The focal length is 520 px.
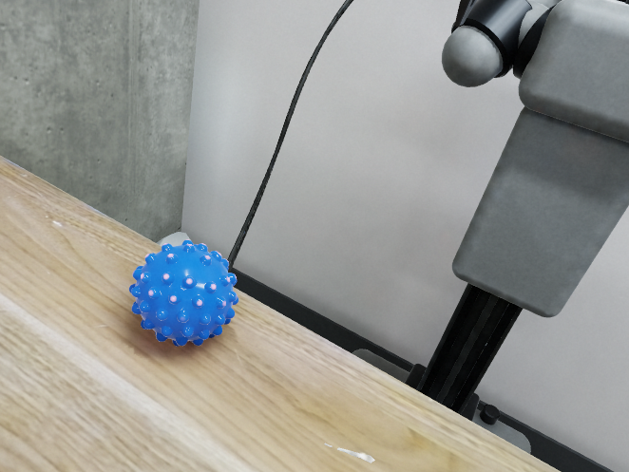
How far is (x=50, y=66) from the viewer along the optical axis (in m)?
1.030

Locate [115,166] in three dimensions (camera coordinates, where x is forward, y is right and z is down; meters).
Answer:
(1.305, -0.507, -0.176)

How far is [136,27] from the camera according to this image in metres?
1.179

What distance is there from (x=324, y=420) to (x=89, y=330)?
149mm

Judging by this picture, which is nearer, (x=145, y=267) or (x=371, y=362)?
(x=145, y=267)

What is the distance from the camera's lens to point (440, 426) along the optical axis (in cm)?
30.2

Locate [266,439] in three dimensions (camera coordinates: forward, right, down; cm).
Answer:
(26.9, -2.5, 10.7)

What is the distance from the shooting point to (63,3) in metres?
0.997

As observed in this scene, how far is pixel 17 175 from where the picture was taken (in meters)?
0.426

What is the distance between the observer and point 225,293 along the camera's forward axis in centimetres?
29.5

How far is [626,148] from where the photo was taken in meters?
0.639

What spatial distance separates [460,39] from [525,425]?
108.1 cm

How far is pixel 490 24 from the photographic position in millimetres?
643

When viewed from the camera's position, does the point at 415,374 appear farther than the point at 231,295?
Yes

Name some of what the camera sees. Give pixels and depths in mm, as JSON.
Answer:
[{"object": "blue spiky ball", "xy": [194, 299], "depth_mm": 278}]

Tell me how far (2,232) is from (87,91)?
0.881 metres

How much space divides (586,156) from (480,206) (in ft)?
0.495

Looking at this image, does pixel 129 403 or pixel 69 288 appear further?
pixel 69 288
